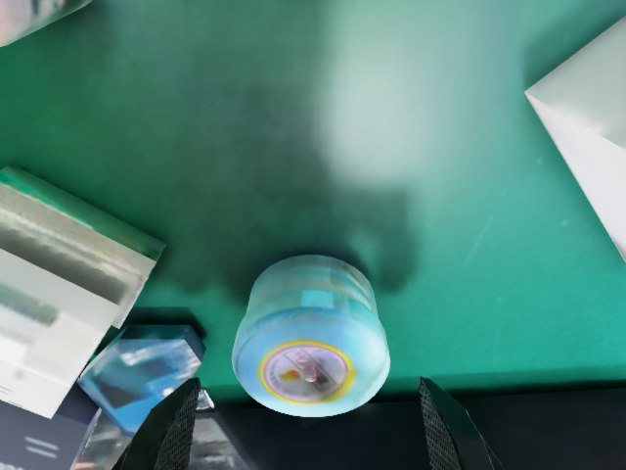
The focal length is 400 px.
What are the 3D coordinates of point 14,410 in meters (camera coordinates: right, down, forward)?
(-0.122, 0.071, 0.163)

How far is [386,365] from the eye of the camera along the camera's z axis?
131 mm

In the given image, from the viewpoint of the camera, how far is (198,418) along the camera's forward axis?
0.189 m

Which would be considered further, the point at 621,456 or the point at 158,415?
the point at 621,456

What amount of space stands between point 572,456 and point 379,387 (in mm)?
93

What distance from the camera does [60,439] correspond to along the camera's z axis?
6.74 inches

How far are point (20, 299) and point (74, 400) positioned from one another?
0.070 m

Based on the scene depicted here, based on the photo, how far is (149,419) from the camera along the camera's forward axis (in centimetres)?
10.5

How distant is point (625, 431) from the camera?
0.167 metres

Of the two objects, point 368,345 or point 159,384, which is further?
point 159,384

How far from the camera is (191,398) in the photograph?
0.394 ft

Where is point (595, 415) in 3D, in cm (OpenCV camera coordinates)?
(12.2, 7.8, 17.4)

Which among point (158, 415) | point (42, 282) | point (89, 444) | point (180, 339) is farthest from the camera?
point (89, 444)

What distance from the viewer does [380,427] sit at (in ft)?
0.583

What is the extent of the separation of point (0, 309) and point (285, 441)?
0.392ft

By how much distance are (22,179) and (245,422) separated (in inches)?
5.25

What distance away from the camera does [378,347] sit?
0.126m
